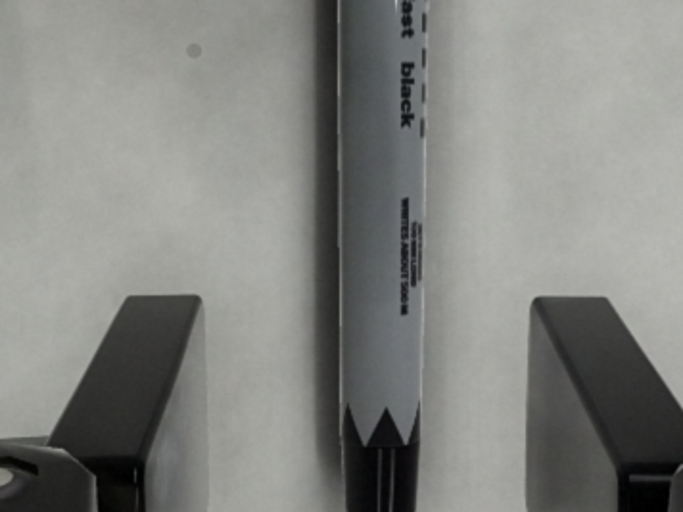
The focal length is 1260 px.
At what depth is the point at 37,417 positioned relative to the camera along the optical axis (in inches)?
6.14

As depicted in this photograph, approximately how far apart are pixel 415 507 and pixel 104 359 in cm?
6.3

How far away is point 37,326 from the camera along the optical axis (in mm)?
155

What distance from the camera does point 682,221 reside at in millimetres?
153

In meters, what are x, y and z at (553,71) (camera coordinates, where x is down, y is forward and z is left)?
(-0.022, 0.151, -0.026)

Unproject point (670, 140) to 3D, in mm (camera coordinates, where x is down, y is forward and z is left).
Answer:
(-14, 152, -40)

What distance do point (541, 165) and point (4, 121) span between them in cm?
6.5

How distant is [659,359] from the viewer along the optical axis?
15.5 centimetres

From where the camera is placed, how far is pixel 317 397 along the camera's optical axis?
15.5cm

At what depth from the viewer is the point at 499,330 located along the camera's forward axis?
6.08 inches

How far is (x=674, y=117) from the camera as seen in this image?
15.1 cm

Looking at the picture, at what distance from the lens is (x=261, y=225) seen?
6.03 inches

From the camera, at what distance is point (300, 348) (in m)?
0.155

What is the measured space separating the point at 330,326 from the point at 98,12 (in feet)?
0.155

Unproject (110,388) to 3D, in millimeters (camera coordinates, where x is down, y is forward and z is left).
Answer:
(10, 92, 17)
